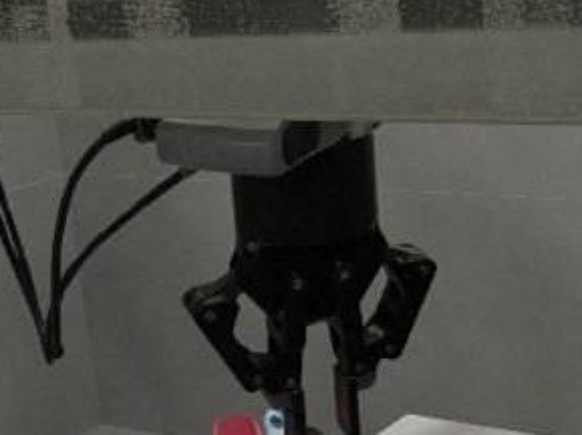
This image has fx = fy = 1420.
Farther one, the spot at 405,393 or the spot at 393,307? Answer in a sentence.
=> Between the spot at 405,393 and the spot at 393,307, the more distant from the lens is the spot at 405,393.
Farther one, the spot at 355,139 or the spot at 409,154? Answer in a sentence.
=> Between the spot at 355,139 and the spot at 409,154, the more distant from the lens is the spot at 409,154.
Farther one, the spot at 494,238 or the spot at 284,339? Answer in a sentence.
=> Between the spot at 494,238 and the spot at 284,339, the more distant from the lens is the spot at 494,238.
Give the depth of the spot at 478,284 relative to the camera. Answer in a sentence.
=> Seen from the camera, the spot at 478,284 lies at a depth of 8.4 feet.
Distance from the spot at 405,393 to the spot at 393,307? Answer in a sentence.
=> The distance separating the spot at 393,307 and the spot at 405,393 is roughly 6.6 feet.
